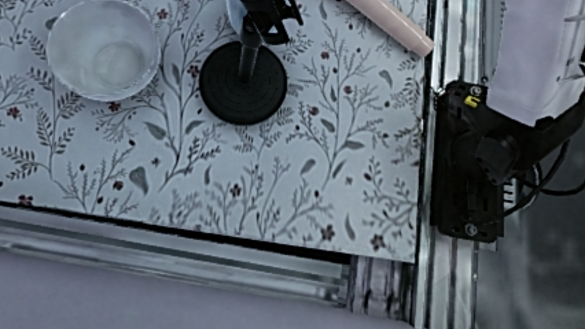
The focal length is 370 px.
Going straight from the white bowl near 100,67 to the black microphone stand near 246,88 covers 0.18 meters.
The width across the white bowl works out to 0.12 meters.
